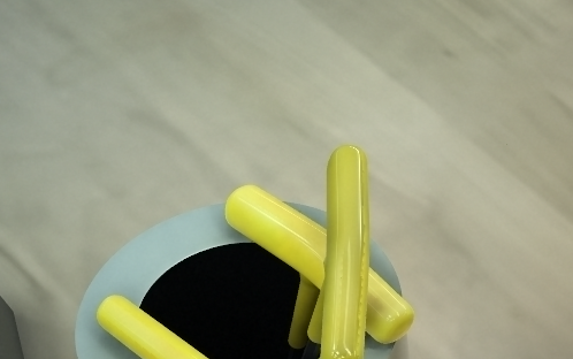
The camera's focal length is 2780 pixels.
Input: Tell me which of point (247, 354) and point (489, 314) is more distant from the lens.
Output: point (489, 314)
Input: Tell me which of point (465, 91) and point (381, 345) is more distant from the lens.
Output: point (465, 91)
Input: Tell me which of point (426, 358) and point (209, 270) is more distant from the lens.
Output: point (426, 358)
Input: Camera-to-point (73, 6) range in millimetres?
Output: 1212
